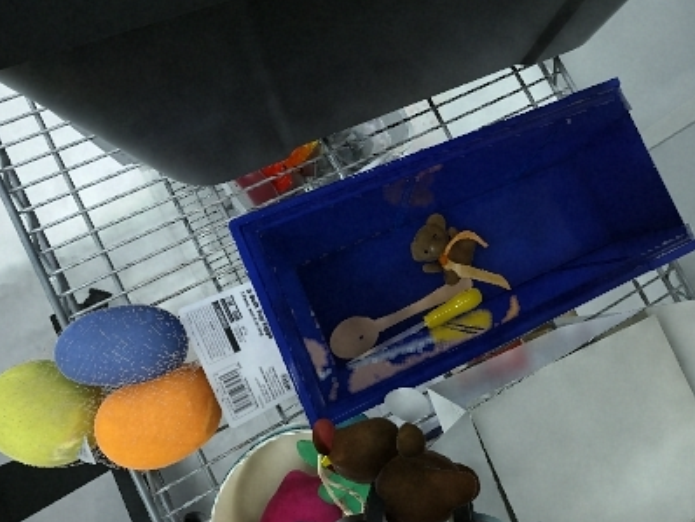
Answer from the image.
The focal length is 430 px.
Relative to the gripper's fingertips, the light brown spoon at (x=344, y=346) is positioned 61 mm to the left, 40 mm up and 176 mm forward.
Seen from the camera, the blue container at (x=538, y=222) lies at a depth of 418 mm.
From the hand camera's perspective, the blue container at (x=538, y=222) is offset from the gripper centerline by 154 mm up.
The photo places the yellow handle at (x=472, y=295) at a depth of 370 mm.
